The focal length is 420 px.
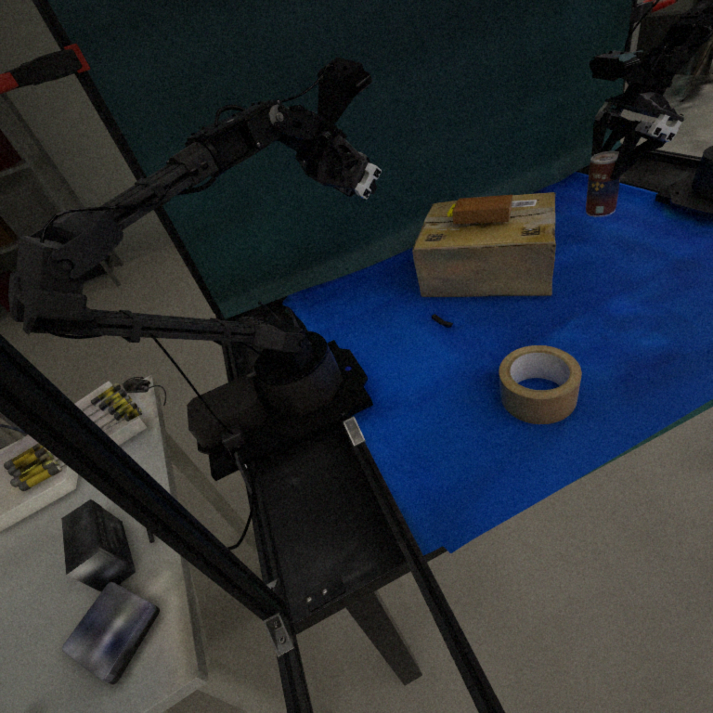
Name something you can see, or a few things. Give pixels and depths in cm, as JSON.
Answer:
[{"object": "closed cardboard box", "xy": [459, 273], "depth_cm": 81.3}, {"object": "dark box", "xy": [94, 543], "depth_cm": 55.9}, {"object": "brown block", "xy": [499, 213], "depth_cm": 78.0}, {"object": "case", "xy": [101, 655], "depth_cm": 49.8}]

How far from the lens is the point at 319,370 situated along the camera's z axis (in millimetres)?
642

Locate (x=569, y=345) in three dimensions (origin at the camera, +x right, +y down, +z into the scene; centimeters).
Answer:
(34.8, -1.7, 68.2)

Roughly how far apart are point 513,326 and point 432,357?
0.521 ft

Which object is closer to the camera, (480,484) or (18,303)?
(18,303)

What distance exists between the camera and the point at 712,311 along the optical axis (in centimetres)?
66.1

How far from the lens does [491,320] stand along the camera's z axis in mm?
775

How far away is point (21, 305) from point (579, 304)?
806mm

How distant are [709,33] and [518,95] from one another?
1.366 ft

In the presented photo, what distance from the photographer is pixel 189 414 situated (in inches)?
26.38

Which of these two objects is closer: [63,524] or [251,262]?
[63,524]

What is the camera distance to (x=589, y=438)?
21.77 inches

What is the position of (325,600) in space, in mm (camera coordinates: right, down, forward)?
(-36, 282, 483)

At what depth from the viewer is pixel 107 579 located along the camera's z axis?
22.51 inches

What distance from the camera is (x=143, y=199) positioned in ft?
1.411

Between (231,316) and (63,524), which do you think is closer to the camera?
(63,524)

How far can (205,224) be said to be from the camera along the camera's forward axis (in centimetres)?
88.1

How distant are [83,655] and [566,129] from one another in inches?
55.01
